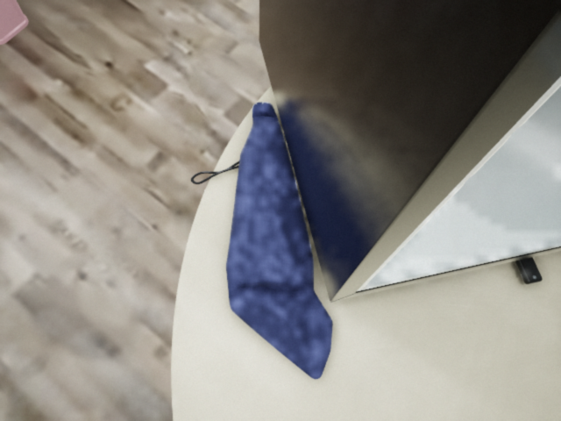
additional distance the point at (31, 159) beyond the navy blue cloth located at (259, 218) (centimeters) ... 85.3
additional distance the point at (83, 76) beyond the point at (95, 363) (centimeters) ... 33.2
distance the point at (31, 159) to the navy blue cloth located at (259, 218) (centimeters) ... 112.3
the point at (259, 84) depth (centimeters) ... 144.3
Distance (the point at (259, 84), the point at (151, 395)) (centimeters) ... 97.5
